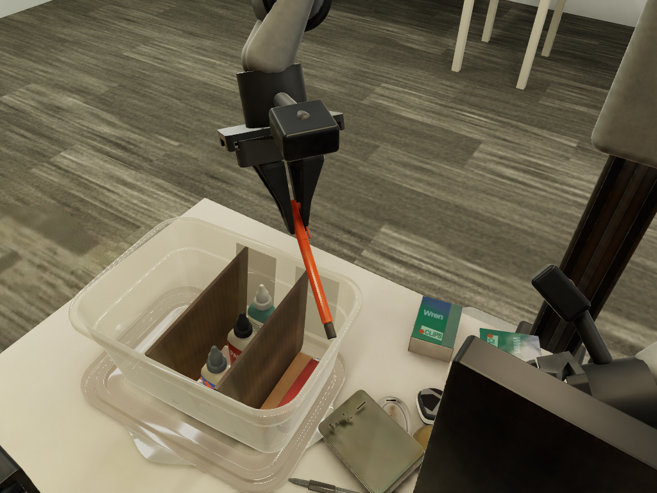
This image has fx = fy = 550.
Is the clear bin at pixel (168, 269) less than 0.3 m from the camera? Reply YES or NO.
=> NO
Please report the distance between the lens and the surface at (465, 199). Report lengths in metres.
=> ~2.14 m
Nearer to camera: the surface at (637, 475), or the surface at (525, 234)?
=> The surface at (637, 475)
I'd like the distance from the camera to the surface at (126, 481). Report lengths in metres.
=> ~0.57 m
How much distance separates the camera from the surface at (480, 177)? Report lengths in metres.
=> ~2.25 m
How far away from the viewer does the surface at (296, 367) sit? Report lengths in metres.
=> ~0.66 m
How far apart, point to point, are the clear bin at pixel (168, 269) and the surface at (296, 367)? Report lengths in metres.
=> ~0.20 m
For the log: distance between the surface at (465, 199) and the surface at (637, 475)? Report lengths in metres.
=> ~2.03 m
